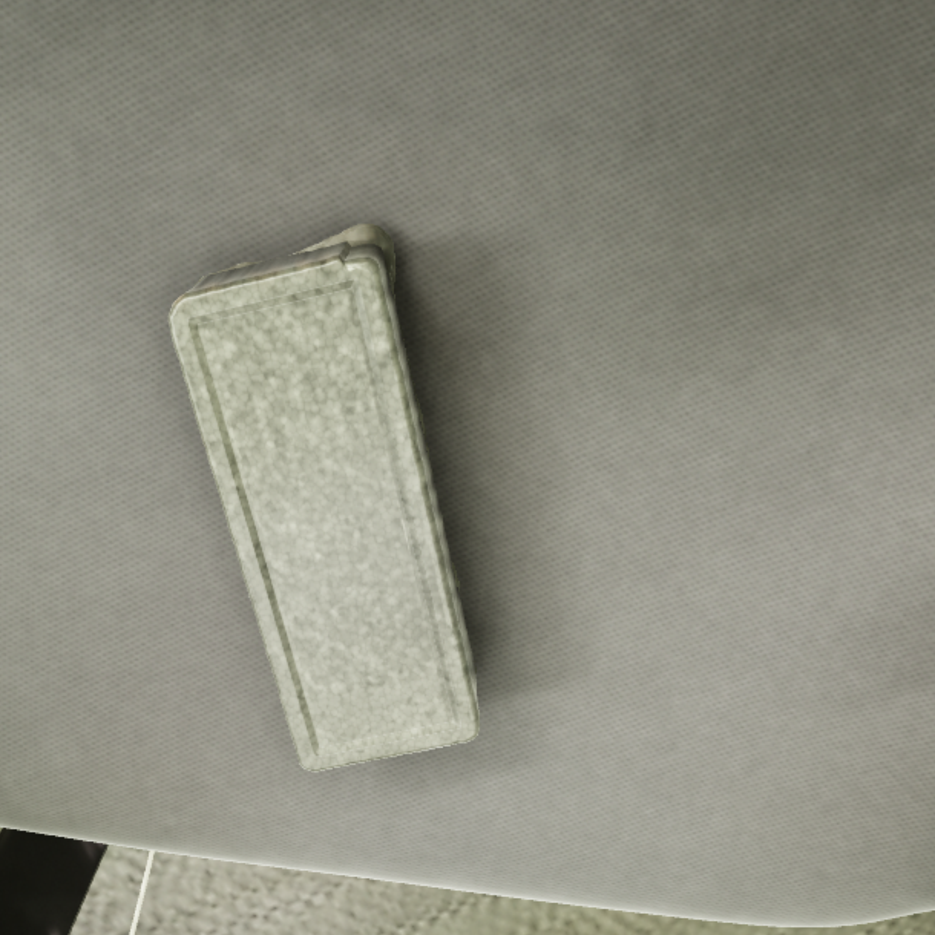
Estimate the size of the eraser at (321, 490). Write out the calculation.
Physical size ≈ 12.7 cm
Opposite edges: (276, 259), (374, 760)
Apparent size = √((374 - 276)² + (760 - 259)²) = 510 px
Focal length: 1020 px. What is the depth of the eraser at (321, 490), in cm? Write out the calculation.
Depth = focal length · physical size / apparent size = 1020 · 12.7 / 510 = 25.4 cm
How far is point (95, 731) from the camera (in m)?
0.299
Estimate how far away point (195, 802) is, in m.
0.312
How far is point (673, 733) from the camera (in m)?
0.296
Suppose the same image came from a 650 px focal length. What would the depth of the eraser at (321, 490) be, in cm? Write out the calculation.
Depth = focal length · physical size / apparent size = 650 · 12.7 / 510 = 16.2 cm
